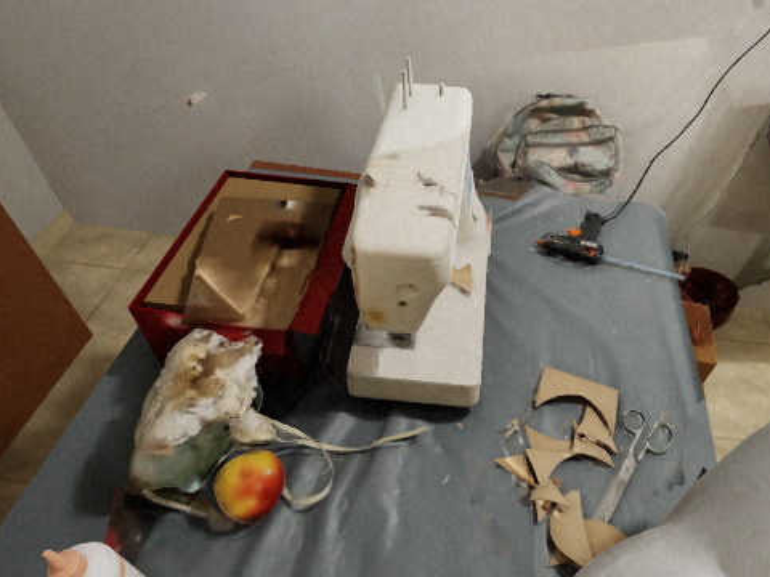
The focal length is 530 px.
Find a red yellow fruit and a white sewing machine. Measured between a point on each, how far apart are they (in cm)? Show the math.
Red yellow fruit: pixel (243, 481), depth ≈ 54.8 cm
White sewing machine: pixel (437, 361), depth ≈ 66.0 cm
Gap across the image ≈ 22.7 cm
Depth gap = 66.0 - 54.8 = 11.2 cm
Straight-line distance = √(gap across the image² + depth gap²) = √(22.7² + 11.2²) = 25.3 cm
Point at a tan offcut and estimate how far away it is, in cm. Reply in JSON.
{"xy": [547, 460], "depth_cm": 63.6}
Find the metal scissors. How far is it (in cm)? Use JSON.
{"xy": [608, 504], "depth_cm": 60.9}
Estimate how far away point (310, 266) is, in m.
0.686
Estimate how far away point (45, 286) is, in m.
1.544
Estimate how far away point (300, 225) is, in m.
0.735
